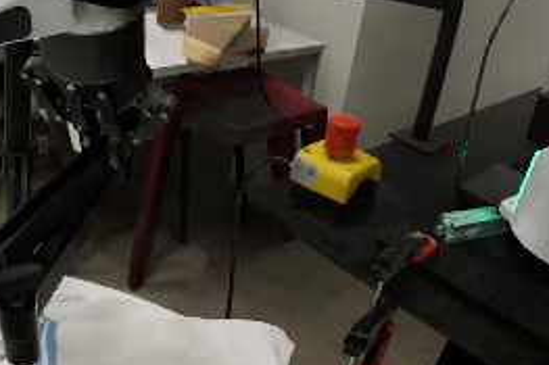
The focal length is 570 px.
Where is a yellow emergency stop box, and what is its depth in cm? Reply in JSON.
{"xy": [353, 188], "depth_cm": 59.9}
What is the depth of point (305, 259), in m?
1.93
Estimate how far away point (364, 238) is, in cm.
59.6
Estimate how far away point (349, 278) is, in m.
1.86
